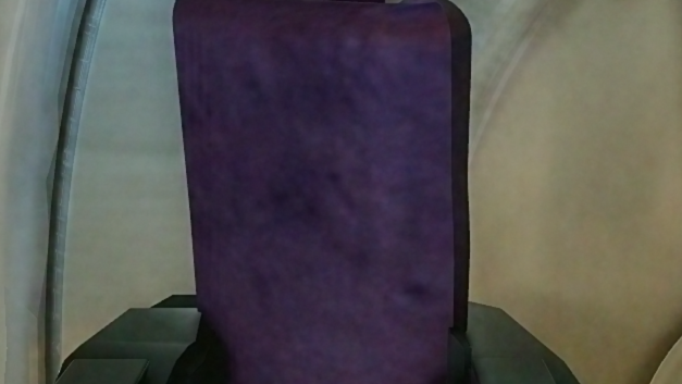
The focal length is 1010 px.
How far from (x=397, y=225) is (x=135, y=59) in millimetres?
61

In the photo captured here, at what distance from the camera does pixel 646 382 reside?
0.18 m

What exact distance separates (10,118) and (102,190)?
23mm

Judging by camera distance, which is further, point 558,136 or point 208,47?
point 558,136

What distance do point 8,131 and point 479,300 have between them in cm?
10.4

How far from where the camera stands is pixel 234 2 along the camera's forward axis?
0.457 ft

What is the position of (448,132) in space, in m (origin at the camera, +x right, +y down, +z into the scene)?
(0.014, -0.008, 0.135)

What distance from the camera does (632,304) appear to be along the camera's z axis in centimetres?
18.6

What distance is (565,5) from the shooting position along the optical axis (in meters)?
0.19

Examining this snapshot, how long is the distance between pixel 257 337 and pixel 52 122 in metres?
0.06

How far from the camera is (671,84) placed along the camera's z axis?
17.5 cm

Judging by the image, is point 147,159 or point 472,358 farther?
point 147,159

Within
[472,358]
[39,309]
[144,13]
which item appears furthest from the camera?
[39,309]

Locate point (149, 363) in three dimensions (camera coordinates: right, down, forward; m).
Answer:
(-0.025, 0.023, 0.135)

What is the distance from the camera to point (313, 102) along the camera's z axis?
137 mm

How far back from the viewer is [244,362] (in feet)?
0.49

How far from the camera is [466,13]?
197 millimetres
